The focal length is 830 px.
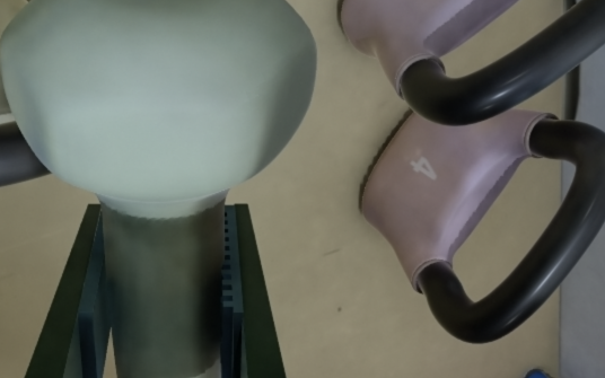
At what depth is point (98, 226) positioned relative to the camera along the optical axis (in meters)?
0.192

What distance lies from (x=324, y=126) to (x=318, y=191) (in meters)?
0.052

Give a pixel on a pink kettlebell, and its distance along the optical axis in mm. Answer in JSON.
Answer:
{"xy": [424, 198], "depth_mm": 595}

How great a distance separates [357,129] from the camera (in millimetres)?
618

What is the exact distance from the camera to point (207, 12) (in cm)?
13.5

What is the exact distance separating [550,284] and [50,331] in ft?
1.356

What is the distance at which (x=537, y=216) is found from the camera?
738 mm

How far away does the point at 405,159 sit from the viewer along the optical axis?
0.610 metres

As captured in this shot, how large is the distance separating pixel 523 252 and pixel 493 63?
1.100ft

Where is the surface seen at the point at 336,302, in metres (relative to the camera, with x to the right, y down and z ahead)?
(0.027, 0.093, 0.683)

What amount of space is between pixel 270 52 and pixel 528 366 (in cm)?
74.5

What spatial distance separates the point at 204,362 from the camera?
0.190 metres

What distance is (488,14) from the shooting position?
20.52 inches

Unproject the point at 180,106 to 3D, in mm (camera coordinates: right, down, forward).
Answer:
(-19, -13, 128)

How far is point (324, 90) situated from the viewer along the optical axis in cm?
59.1
